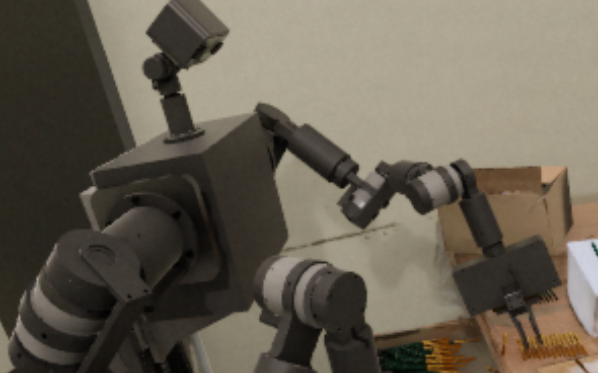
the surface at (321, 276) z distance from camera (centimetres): 51.1
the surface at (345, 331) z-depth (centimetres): 50.9
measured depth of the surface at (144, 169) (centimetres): 80.7
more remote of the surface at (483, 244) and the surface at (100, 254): surface at (483, 244)
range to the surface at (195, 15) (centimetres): 83.8
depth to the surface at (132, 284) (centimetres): 56.7
